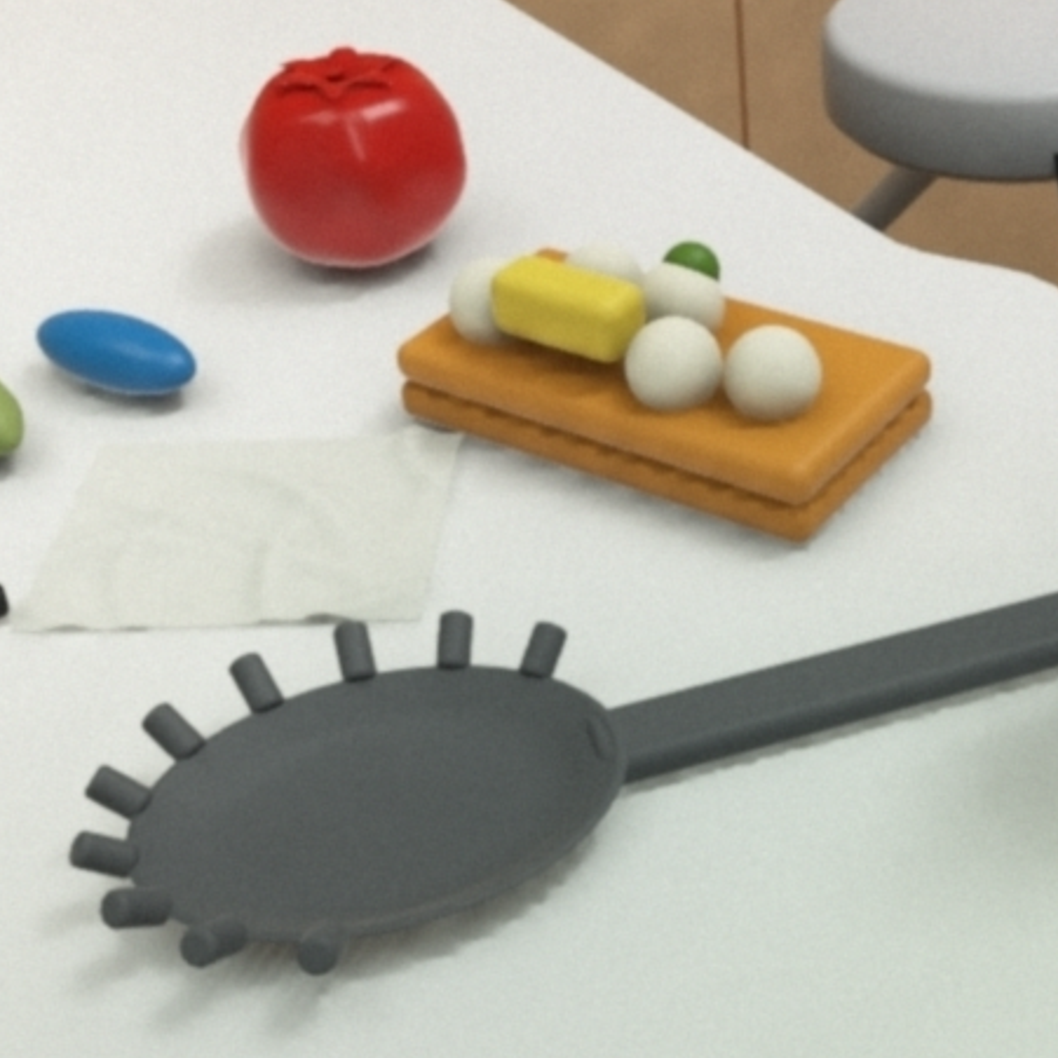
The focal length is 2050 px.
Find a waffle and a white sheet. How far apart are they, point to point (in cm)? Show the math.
Waffle: pixel (594, 357), depth ≈ 64.2 cm
White sheet: pixel (315, 512), depth ≈ 64.1 cm
Offset in the image plane ≈ 10.0 cm
Depth offset = 64.2 - 64.1 = 0.1 cm
Straight-line distance = sqrt(offset in the image plane^2 + depth offset^2) = sqrt(10.0^2 + 0.1^2) = 10.0 cm
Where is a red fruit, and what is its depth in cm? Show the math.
Location: (329, 195)
Edges: (246, 185), (459, 129)
Apparent size = sqrt((459 - 246)^2 + (185 - 129)^2) = 220 px
Physical size ≈ 8.0 cm
Distance = focal length * physical size / apparent size = 2050 * 8.0 / 220 = 74.5 cm
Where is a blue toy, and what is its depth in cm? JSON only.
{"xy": [148, 357], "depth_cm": 68.7}
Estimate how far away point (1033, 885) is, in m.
0.506
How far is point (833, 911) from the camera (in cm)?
50.1
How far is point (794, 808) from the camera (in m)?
0.531
